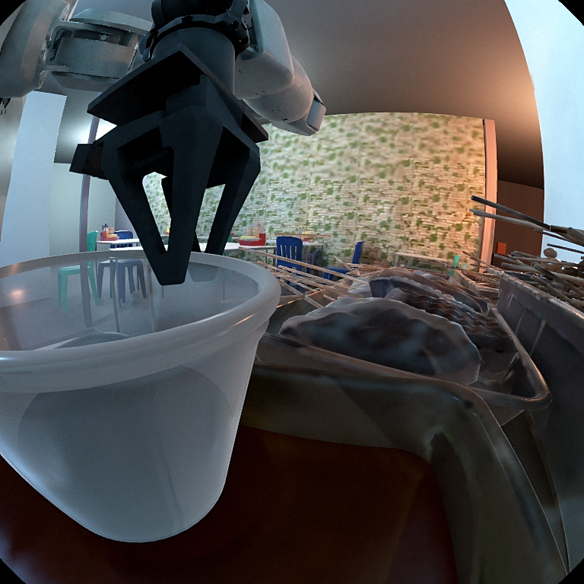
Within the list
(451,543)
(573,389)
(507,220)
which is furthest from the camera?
(507,220)

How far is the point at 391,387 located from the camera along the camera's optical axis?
0.444 feet

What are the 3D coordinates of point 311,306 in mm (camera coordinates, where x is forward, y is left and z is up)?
(364, -26, -20)

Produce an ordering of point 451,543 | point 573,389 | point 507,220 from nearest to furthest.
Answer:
1. point 451,543
2. point 573,389
3. point 507,220

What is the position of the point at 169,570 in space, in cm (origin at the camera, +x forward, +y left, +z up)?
(5.4, 4.4, -10.1)

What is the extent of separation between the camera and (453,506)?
0.081 m

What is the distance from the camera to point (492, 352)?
18.9 centimetres

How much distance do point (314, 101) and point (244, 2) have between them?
41.5cm

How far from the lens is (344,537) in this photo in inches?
3.05

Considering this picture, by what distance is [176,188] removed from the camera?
4.07 inches

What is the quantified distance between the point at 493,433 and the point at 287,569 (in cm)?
10.3

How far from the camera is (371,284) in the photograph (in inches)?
10.98

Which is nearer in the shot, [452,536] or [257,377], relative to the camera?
[452,536]

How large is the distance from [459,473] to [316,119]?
59.6 cm

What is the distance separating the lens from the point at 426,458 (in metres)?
0.119

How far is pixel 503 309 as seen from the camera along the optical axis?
0.286 meters

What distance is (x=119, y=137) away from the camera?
10.1 centimetres

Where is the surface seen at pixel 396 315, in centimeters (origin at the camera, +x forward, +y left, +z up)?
(20.2, -8.2, -1.8)

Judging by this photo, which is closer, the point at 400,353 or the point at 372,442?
the point at 372,442

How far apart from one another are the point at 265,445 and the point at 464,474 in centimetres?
10.5

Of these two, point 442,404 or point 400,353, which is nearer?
point 442,404

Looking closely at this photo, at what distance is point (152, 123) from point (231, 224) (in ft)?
0.236

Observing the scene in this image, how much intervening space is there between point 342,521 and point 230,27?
10.73 inches
